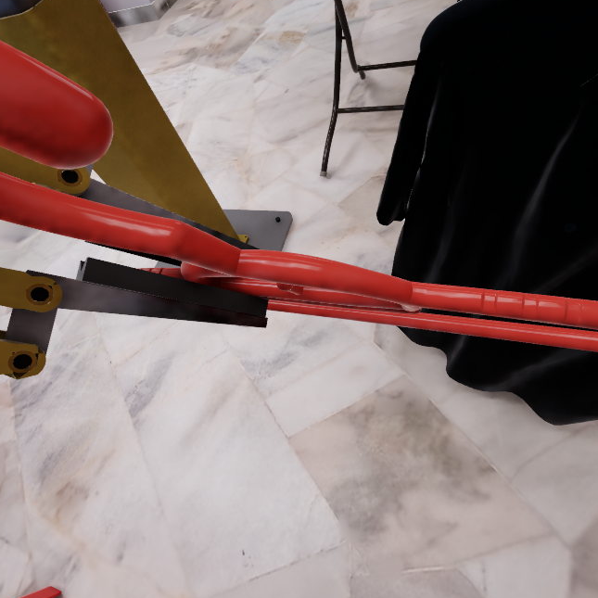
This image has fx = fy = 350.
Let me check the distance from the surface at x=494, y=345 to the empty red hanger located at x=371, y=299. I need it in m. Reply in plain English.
Around 0.566 m.
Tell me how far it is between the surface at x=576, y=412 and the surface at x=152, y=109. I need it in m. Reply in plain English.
Roughly 0.982 m in a straight line.
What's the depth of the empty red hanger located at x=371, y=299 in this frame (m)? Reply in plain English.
Roughly 0.115 m from the viewpoint.
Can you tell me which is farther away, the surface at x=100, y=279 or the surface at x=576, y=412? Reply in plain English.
It would be the surface at x=576, y=412.
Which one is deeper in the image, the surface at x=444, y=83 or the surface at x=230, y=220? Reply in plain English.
The farther one is the surface at x=230, y=220.
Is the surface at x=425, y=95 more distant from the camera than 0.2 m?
yes
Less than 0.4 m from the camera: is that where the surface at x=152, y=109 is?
no
